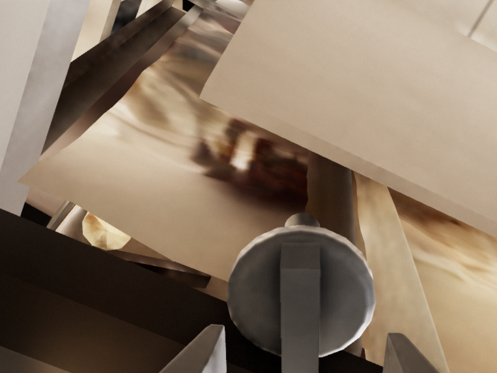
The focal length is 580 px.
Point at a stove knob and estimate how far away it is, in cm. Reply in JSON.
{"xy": [305, 296], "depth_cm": 11.8}
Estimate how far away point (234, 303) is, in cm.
13.1
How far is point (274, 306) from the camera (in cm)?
13.0
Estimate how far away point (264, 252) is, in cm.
12.6
